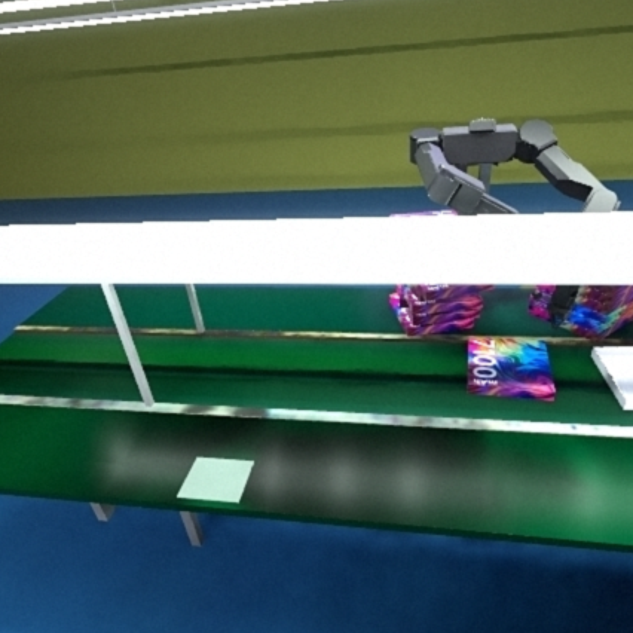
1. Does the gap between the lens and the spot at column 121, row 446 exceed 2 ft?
yep
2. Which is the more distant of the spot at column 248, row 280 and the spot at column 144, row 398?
spot at column 144, row 398
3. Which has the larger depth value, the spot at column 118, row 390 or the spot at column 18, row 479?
spot at column 118, row 390
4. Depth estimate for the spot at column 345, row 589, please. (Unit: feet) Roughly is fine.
6
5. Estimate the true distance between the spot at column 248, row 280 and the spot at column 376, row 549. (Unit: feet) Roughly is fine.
4
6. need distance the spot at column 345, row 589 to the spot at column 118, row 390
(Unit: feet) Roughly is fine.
4
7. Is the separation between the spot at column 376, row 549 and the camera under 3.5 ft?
nope
